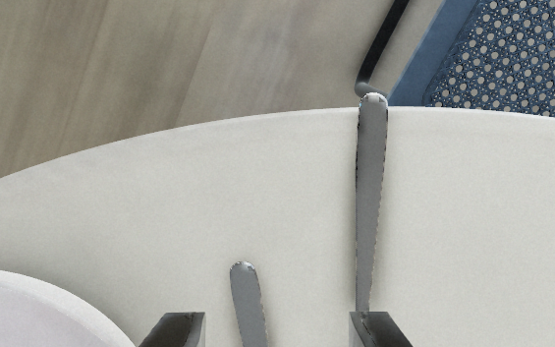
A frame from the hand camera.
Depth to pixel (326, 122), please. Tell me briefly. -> The estimated depth of pixel (326, 122) from the camera is 0.265m.
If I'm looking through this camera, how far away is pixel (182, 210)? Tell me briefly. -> In camera coordinates, pixel (182, 210) has a depth of 0.273m.
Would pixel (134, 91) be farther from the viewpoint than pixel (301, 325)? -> yes
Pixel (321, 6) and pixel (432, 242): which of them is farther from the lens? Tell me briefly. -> Comparing pixel (432, 242) and pixel (321, 6), the more distant object is pixel (321, 6).
